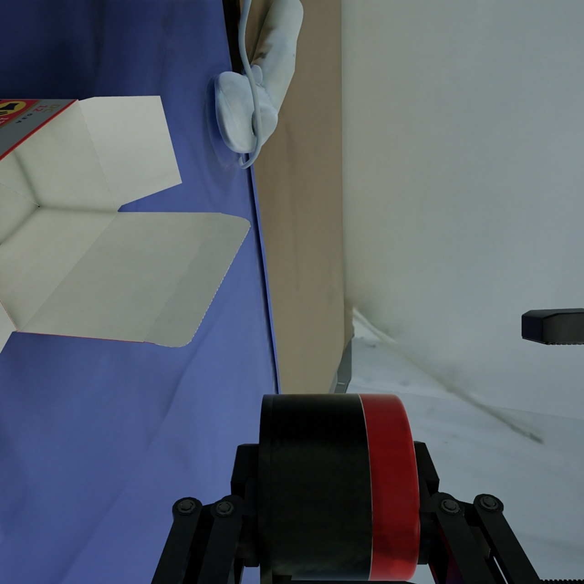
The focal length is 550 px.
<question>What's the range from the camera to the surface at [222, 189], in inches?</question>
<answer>It's roughly 19 in from the lens.</answer>
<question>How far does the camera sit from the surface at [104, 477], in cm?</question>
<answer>The surface at [104, 477] sits about 36 cm away.</answer>
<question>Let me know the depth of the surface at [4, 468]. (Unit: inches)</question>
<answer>Its depth is about 11 in.</answer>
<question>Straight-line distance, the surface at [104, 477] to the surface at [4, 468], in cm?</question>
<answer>About 10 cm apart.</answer>
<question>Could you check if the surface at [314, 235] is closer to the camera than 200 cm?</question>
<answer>Yes</answer>
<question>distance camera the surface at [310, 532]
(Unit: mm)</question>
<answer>137 mm.</answer>
